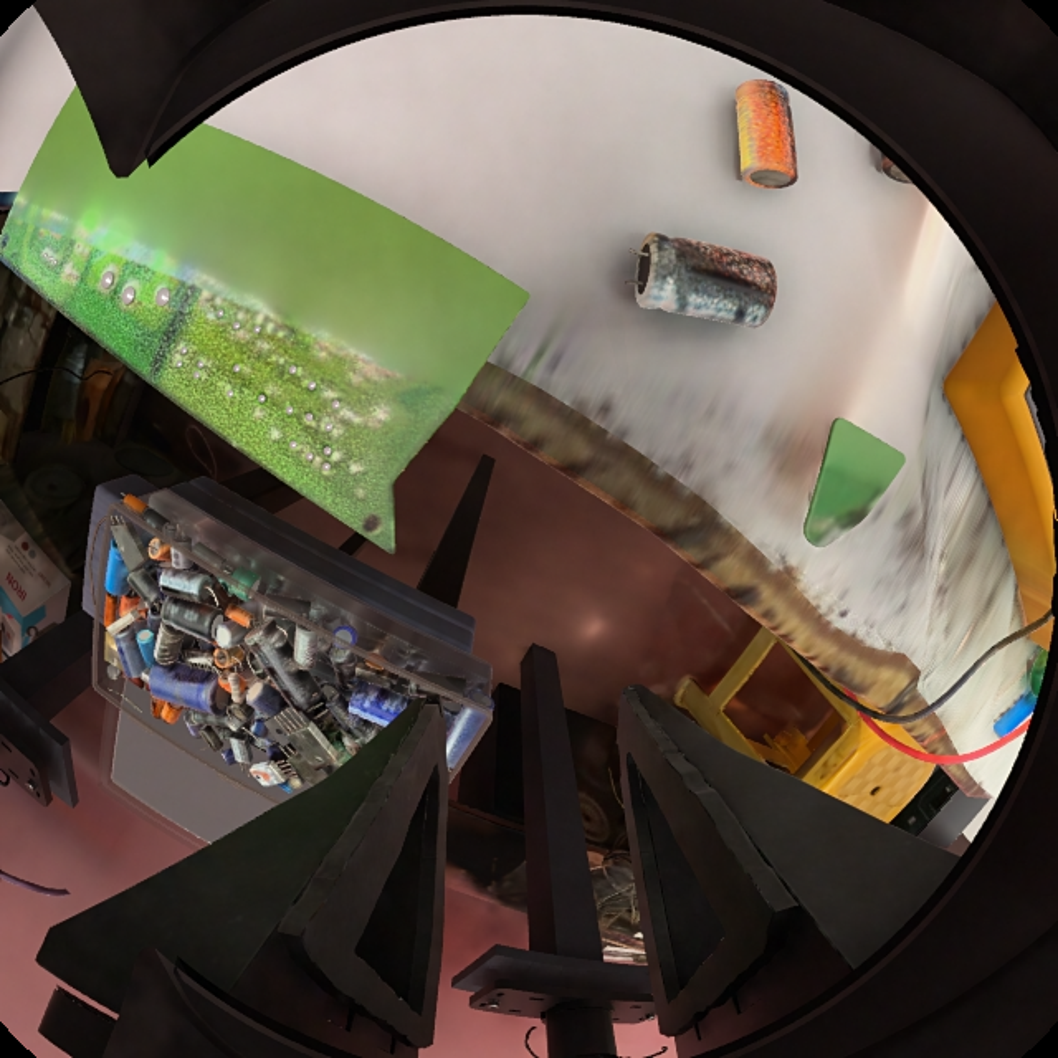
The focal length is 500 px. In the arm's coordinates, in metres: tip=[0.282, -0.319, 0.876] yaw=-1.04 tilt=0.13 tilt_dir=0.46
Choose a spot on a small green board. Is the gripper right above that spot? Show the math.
Small green board: pixel (845, 473)
Going straight down, the gripper lands at: (515, 428)
Offset right in the picture: about 0.083 m
Offset up in the picture: about 0.043 m, ignoring height (the point only appears below the landing spot because of the viewpoint)
Picture right, in the arm's axes = (cos(yaw), sin(yaw)) = (cos(-1.04), sin(-1.04)) = (0.506, -0.862)
Picture up, in the arm's axes = (-sin(yaw), cos(yaw)) = (0.862, 0.506)
Move = offset right * picture right + offset up * picture up = 0.083 * (0.506, -0.862) + 0.043 * (0.862, 0.506) = (0.079, -0.050) m
Target = tip + move = (0.282, -0.319) + (0.079, -0.050) = (0.361, -0.369) m
Distance to move = sqrt(0.079^2 + (-0.050)^2) = 0.093 m
Lined up (within 0.02 m)? 0.093 >= 0.02, so no
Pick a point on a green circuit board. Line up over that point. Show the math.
Green circuit board: pixel (295, 316)
Going straight down, the gripper lands at: (515, 428)
Offset right in the picture: about -0.049 m
Offset up in the picture: about 0.083 m
Picture right, in the arm's axes = (cos(yaw), sin(yaw)) = (cos(-1.04), sin(-1.04)) = (0.506, -0.862)
Picture up, in the arm's axes = (-sin(yaw), cos(yaw)) = (0.862, 0.506)
Move = offset right * picture right + offset up * picture up = -0.049 * (0.506, -0.862) + 0.083 * (0.862, 0.506) = (0.047, 0.084) m
Target = tip + move = (0.282, -0.319) + (0.047, 0.084) = (0.329, -0.235) m
Distance to move = sqrt(0.047^2 + 0.084^2) = 0.096 m
Lined up before moving (within 0.02 m)? 0.096 >= 0.02, so no
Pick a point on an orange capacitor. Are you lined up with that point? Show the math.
Orange capacitor: pixel (772, 151)
Going straight down, the gripper lands at: (515, 428)
Offset right in the picture: about 0.058 m
Offset up in the picture: about 0.118 m
Picture right, in the arm's axes = (cos(yaw), sin(yaw)) = (cos(-1.04), sin(-1.04)) = (0.506, -0.862)
Picture up, in the arm's axes = (-sin(yaw), cos(yaw)) = (0.862, 0.506)
Move = offset right * picture right + offset up * picture up = 0.058 * (0.506, -0.862) + 0.118 * (0.862, 0.506) = (0.131, 0.010) m
Target = tip + move = (0.282, -0.319) + (0.131, 0.010) = (0.413, -0.309) m
Distance to move = sqrt(0.131^2 + 0.010^2) = 0.131 m
Lined up (within 0.02 m)? 0.131 >= 0.02, so no
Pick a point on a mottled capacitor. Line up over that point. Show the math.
Mottled capacitor: pixel (698, 285)
Going straight down, the gripper lands at: (515, 428)
Offset right in the picture: about 0.036 m
Offset up in the picture: about 0.083 m
Picture right, in the arm's axes = (cos(yaw), sin(yaw)) = (cos(-1.04), sin(-1.04)) = (0.506, -0.862)
Picture up, in the arm's axes = (-sin(yaw), cos(yaw)) = (0.862, 0.506)
Move = offset right * picture right + offset up * picture up = 0.036 * (0.506, -0.862) + 0.083 * (0.862, 0.506) = (0.090, 0.011) m
Target = tip + move = (0.282, -0.319) + (0.090, 0.011) = (0.372, -0.308) m
Distance to move = sqrt(0.090^2 + 0.011^2) = 0.091 m
Lined up before moving (within 0.02 m)? 0.091 >= 0.02, so no
